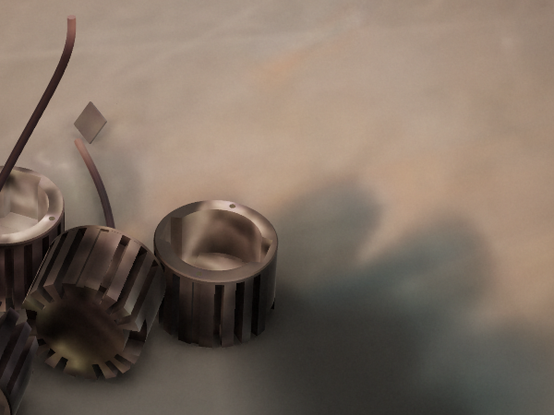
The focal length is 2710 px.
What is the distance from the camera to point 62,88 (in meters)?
1.235

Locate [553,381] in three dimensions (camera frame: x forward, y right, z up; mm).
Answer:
(1103, 112, -71)

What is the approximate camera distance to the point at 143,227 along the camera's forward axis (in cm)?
116.4

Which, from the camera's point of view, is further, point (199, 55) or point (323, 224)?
point (199, 55)

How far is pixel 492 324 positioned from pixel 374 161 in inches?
4.46

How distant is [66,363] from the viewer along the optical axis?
1098mm

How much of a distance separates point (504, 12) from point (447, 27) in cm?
3.1

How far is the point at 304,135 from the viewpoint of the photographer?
47.92 inches

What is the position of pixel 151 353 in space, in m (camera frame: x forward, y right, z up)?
(1.105, -0.051, -0.060)

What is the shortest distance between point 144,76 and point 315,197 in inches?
4.45

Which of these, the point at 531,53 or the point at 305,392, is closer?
the point at 305,392

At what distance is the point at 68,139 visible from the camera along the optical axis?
47.52 inches

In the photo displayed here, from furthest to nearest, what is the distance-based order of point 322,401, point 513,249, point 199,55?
point 199,55, point 513,249, point 322,401

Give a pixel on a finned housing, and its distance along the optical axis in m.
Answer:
(100, 294), 1.069 m

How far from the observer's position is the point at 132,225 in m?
1.165

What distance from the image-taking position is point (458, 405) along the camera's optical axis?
1.090m

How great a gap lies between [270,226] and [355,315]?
0.054 meters

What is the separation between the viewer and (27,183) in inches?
44.61
